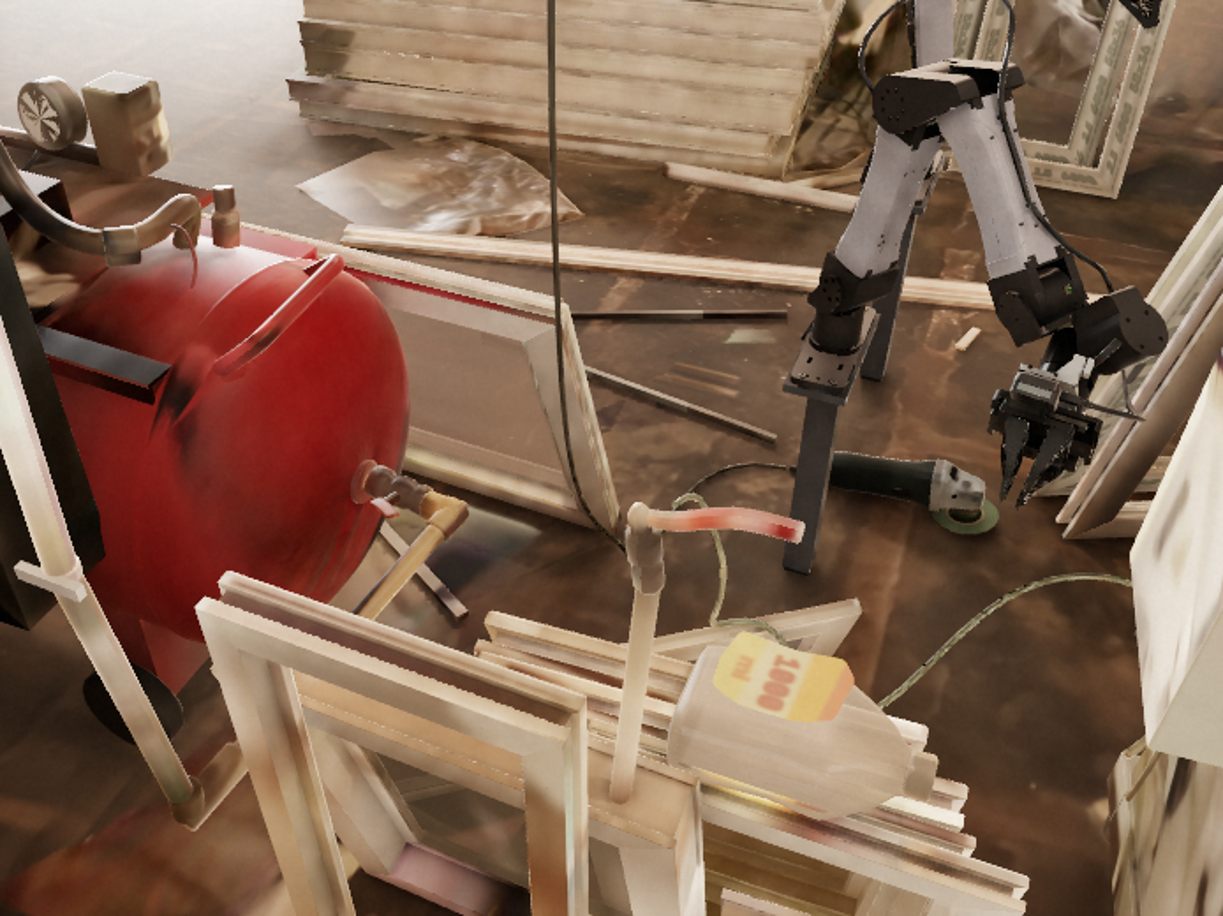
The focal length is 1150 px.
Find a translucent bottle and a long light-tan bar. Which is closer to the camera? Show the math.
Translucent bottle: at (818, 728), depth ≈ 87.8 cm
Long light-tan bar: at (733, 275), depth ≈ 242.4 cm
Compare the depths: 87.8 < 242.4
Closer: translucent bottle
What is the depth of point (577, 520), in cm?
184.1
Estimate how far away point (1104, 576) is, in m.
1.316
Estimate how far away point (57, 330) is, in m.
1.260
